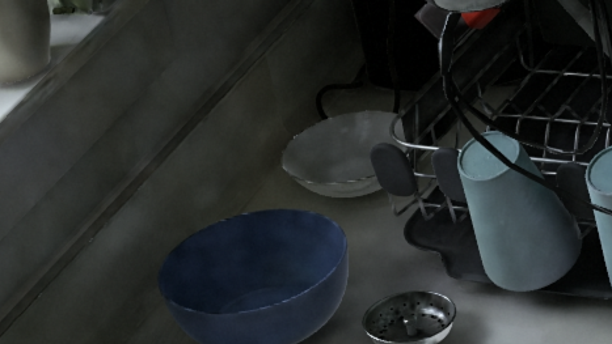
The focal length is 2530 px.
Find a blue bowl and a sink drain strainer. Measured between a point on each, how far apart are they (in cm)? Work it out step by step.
Blue bowl: at (252, 306), depth ≈ 225.9 cm
Sink drain strainer: at (413, 317), depth ≈ 215.7 cm
Gap across the image ≈ 14.3 cm
Depth gap = 225.9 − 215.7 = 10.2 cm
Straight-line distance = √(gap across the image² + depth gap²) = √(14.3² + 10.2²) = 17.6 cm
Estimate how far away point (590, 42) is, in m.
2.453
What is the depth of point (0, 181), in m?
2.113
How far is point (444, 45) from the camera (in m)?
1.932
